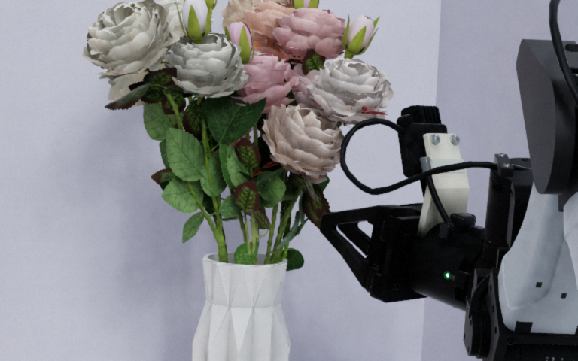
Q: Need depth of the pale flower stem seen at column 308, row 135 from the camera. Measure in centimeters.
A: 110.9 centimetres
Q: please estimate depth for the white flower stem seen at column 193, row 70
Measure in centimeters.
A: 109.7 centimetres
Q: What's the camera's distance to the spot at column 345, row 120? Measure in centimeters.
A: 110.5 centimetres
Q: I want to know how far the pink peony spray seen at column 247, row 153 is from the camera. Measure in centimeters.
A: 113.9 centimetres
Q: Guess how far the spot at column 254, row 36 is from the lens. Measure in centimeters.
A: 121.5 centimetres
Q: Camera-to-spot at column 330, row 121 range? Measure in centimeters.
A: 114.4 centimetres
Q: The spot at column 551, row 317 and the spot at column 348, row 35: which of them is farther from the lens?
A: The spot at column 348, row 35
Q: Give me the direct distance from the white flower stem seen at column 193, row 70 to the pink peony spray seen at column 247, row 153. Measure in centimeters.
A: 8.5 centimetres
